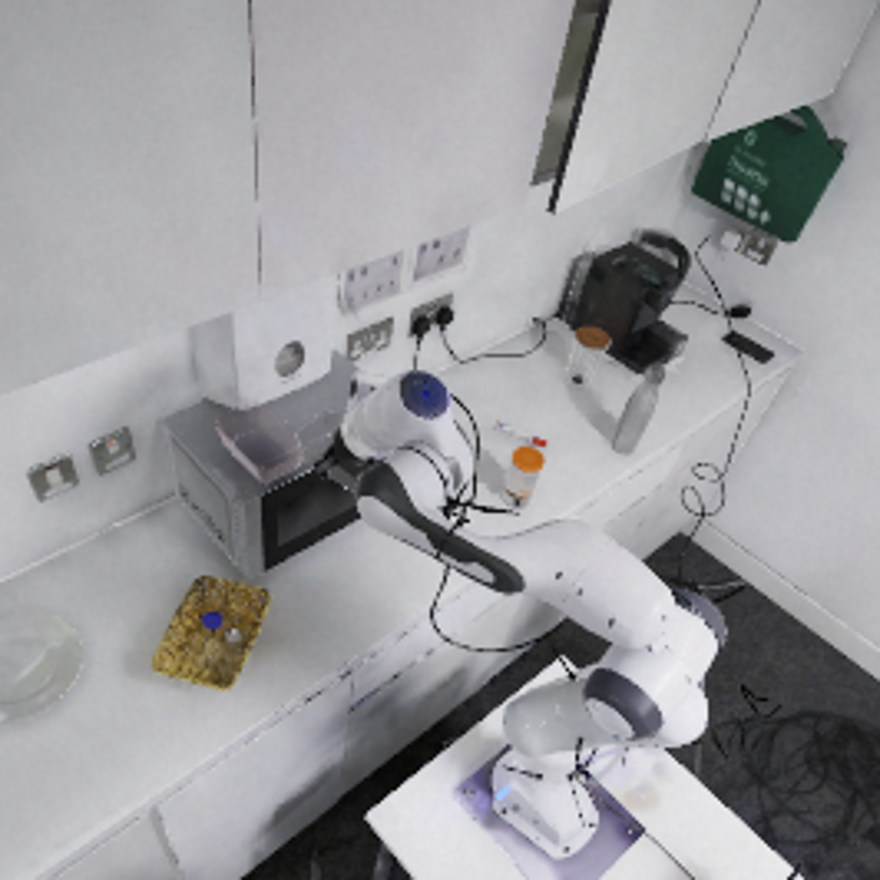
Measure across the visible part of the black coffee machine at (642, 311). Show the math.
Real size ≈ 34.9 cm
Opposite edges: (586, 279), (688, 338)
Size in the image = √((688 − 586)² + (338 − 279)²) = 118 px
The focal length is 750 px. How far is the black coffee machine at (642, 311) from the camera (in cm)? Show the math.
Depth = focal length × real size / size in the image = 750 × 34.9 / 118 = 221.8 cm
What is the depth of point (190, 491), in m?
1.559
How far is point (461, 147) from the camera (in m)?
1.193
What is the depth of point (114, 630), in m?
1.463
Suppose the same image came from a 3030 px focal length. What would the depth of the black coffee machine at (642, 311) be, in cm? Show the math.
Depth = focal length × real size / size in the image = 3030 × 34.9 / 118 = 896.2 cm
